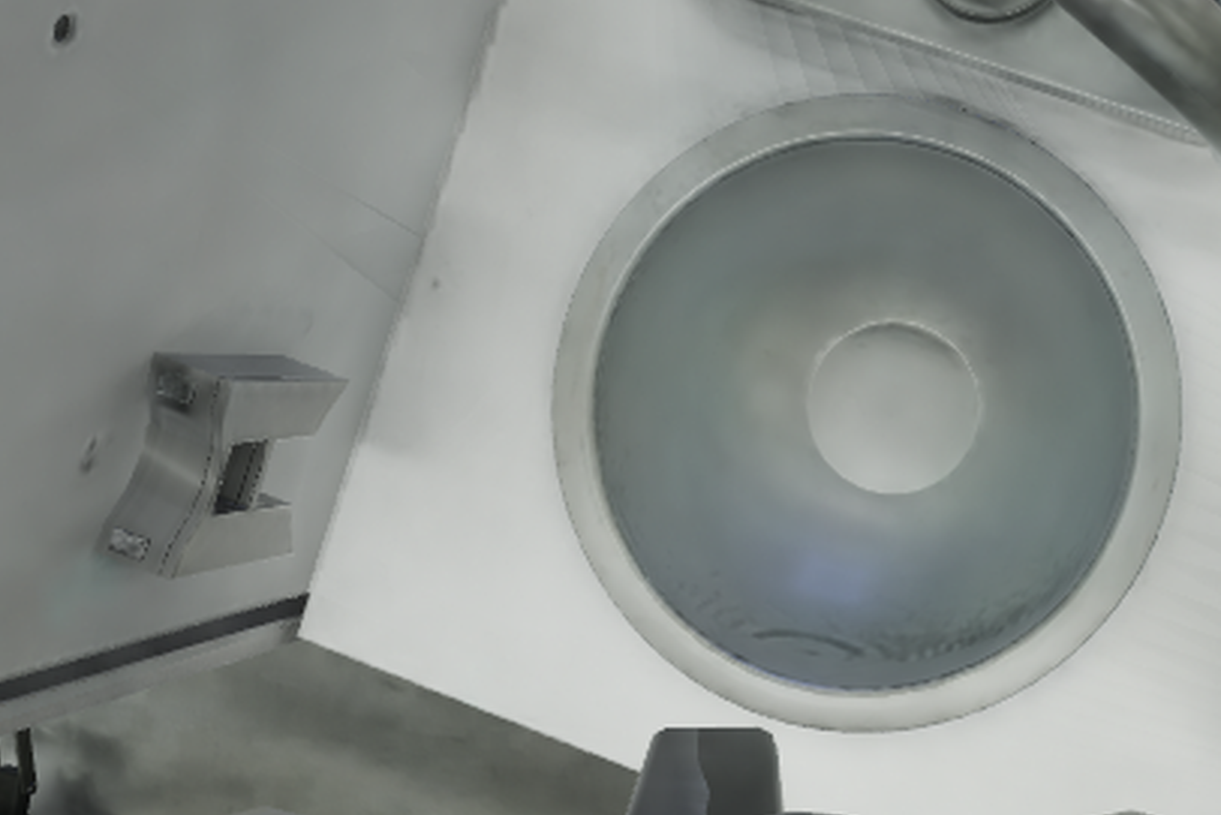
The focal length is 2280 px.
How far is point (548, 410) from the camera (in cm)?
61.0
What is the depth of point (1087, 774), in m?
0.589
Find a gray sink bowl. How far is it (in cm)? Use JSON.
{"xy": [864, 491], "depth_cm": 65.7}
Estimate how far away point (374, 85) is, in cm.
54.7
